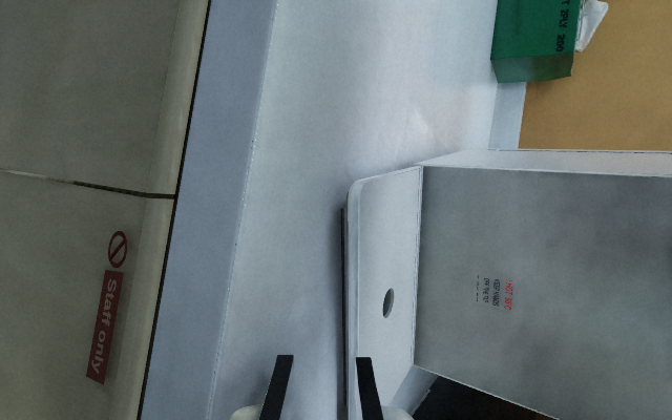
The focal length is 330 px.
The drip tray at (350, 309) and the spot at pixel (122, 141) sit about 7.2 inches from each other.
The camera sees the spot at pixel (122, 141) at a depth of 8.6 inches.
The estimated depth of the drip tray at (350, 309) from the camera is 7.5 inches.
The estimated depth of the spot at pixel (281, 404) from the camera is 4.6 inches.
